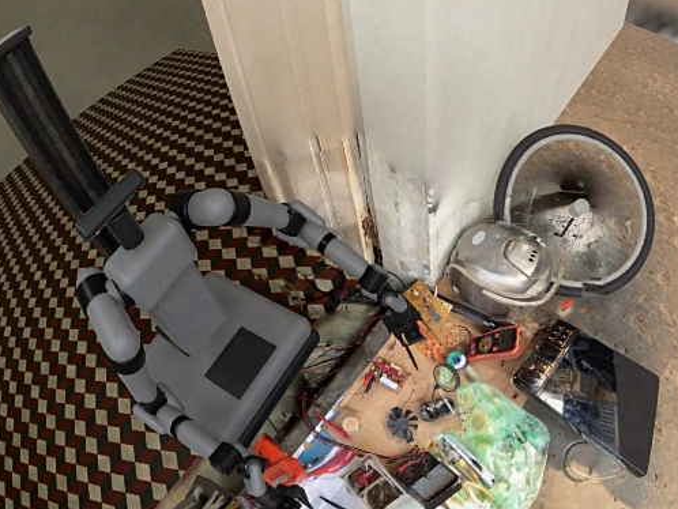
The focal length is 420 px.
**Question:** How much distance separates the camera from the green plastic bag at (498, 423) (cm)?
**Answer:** 101.2 cm

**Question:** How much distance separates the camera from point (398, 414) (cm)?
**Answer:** 109.7 cm

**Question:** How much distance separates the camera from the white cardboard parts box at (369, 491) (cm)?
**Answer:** 89.3 cm

